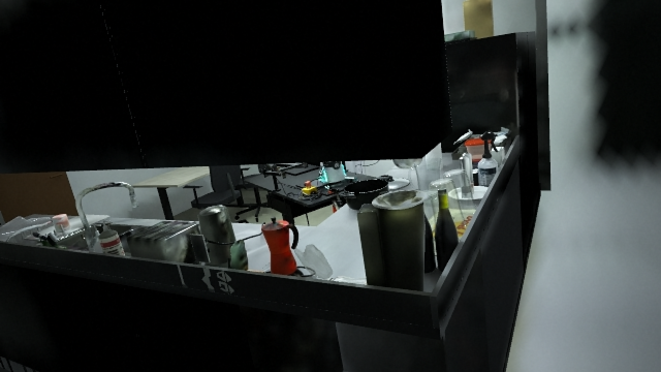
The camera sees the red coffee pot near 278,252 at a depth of 1.57 meters.
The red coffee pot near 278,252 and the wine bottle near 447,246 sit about 0.60 meters from each other.
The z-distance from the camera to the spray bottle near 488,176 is 2.24 meters.
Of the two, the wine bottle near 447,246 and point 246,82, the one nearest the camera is point 246,82.
